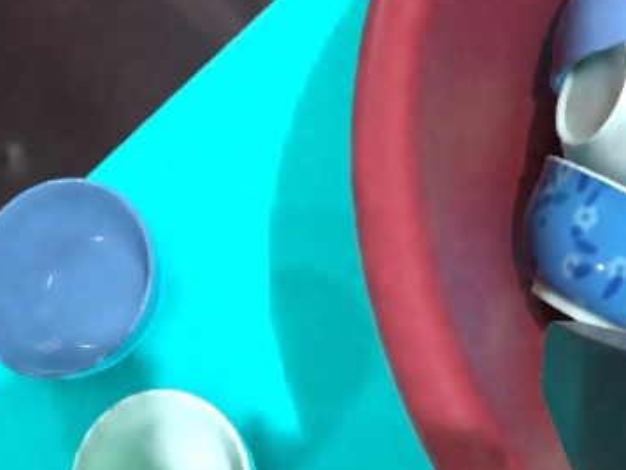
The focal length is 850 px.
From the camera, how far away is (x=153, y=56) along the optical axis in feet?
4.17

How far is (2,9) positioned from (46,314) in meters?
1.08

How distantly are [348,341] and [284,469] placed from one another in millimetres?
66

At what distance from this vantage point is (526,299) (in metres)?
0.35

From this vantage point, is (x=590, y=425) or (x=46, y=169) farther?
(x=46, y=169)

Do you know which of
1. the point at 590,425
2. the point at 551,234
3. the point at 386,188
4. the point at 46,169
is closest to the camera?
the point at 590,425

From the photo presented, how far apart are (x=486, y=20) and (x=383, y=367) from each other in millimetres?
161

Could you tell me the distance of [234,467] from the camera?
38.1 cm

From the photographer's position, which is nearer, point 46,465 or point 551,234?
point 551,234

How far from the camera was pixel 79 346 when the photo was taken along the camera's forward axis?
41.7 cm

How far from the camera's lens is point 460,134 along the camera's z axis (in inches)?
11.80

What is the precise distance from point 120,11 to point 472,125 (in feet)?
3.62

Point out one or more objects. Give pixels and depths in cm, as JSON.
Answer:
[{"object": "light blue bowl", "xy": [619, 11], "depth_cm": 31.1}]

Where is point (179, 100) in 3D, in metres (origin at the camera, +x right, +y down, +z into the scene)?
(-0.071, -0.071, 0.451)

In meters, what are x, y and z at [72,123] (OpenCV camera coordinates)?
(-0.365, -0.169, 1.270)

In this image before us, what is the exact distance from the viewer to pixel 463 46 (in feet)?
0.98

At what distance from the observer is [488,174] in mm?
329

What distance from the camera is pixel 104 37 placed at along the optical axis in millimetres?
1301
